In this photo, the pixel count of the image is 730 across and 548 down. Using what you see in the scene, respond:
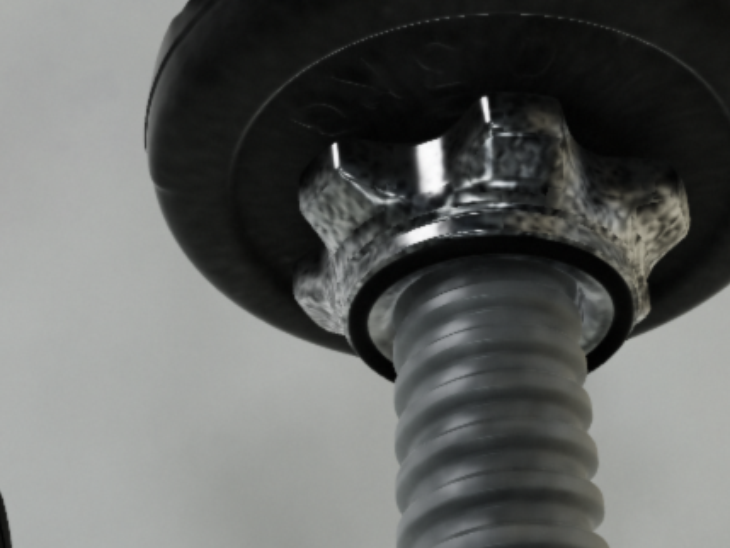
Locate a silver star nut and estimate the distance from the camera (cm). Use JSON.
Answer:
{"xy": [443, 182], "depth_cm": 14.9}

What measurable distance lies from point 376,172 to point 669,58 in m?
0.039

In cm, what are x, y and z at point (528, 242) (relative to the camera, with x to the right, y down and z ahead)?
(1.9, -0.4, 14.6)

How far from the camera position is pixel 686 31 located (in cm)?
14.4

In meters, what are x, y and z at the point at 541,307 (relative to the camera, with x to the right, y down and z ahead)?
(0.022, 0.004, 0.151)

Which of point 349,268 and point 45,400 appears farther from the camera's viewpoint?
point 45,400

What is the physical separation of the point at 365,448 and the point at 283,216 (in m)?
0.406

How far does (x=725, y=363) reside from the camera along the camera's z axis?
590mm

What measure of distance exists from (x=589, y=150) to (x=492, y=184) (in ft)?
0.071

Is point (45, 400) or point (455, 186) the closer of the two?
point (455, 186)

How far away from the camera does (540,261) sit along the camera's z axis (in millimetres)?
150

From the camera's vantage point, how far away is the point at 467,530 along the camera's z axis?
0.440 feet

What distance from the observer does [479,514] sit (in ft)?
0.442

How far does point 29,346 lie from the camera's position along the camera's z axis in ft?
1.853

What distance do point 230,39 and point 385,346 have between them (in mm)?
46

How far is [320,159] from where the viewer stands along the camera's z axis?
0.155m

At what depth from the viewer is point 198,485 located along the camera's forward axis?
0.566 metres
